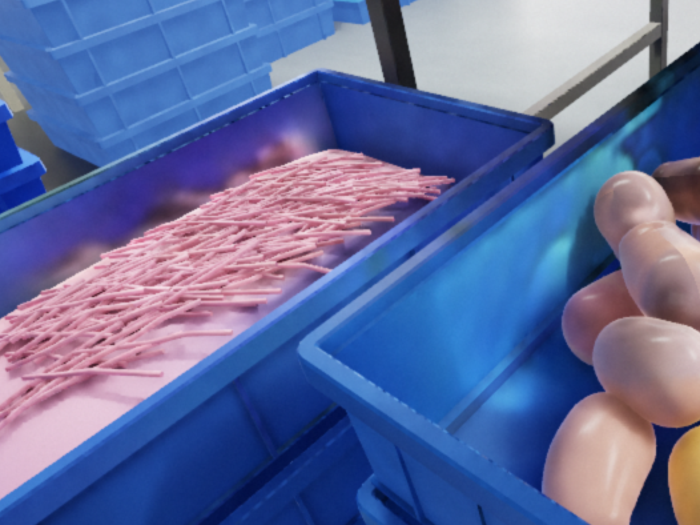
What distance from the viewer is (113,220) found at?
868 mm

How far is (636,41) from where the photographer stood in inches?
61.28

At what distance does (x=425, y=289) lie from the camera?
0.461 m

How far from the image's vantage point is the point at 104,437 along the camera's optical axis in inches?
18.45

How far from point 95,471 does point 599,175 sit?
0.459 metres

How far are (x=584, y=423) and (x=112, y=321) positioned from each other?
0.456 meters

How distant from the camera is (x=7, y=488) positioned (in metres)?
0.586

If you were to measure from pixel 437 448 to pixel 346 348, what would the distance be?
119 millimetres

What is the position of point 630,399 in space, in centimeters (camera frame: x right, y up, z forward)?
(19.1, -9.3, 41.5)

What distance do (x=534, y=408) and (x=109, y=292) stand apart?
44.4cm

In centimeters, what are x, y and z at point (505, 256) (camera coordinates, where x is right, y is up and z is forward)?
(12.7, 0.5, 51.0)

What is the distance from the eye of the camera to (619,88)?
6.367ft

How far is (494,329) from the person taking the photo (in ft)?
1.742

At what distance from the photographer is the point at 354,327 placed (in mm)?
434

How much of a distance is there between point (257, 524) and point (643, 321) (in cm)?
35.8

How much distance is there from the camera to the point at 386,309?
447 mm

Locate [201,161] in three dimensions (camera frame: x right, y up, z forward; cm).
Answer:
(-18.7, 13.4, 91.0)

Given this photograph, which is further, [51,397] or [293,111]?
[293,111]

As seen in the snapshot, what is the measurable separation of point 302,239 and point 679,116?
0.424 metres
